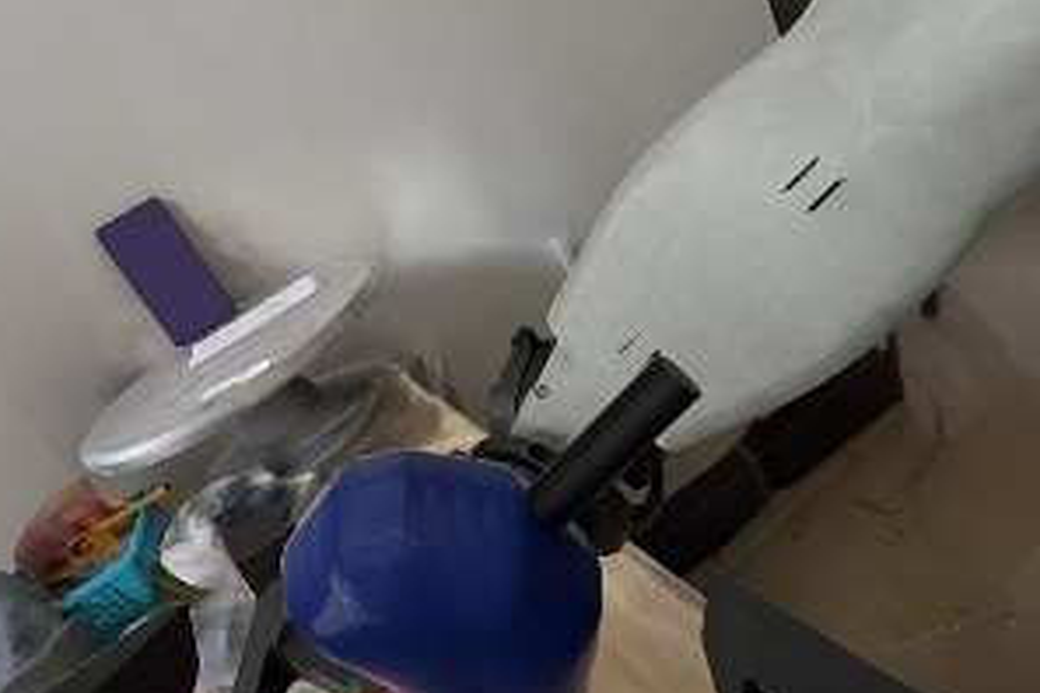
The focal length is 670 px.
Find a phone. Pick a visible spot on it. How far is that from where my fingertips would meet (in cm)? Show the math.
Where the fingertips would meet: pixel (449, 621), depth ~ 10.9 cm
Phone: pixel (180, 302), depth ~ 80.6 cm
Forward = object depth - fingertip depth = 80.6 - 10.9 = 69.7 cm
Right of the fingertips ~ -32.9 cm
Down from the fingertips ~ -7.1 cm
Straight-line distance = sqrt(forward**2 + right**2 + down**2) = sqrt(69.7**2 + (-32.9)**2 + (-7.1)**2) = 77.4 cm
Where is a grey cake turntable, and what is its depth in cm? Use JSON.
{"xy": [320, 425], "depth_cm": 69.0}
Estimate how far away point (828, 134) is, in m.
0.19
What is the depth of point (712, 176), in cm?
20.7
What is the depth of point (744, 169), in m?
0.20
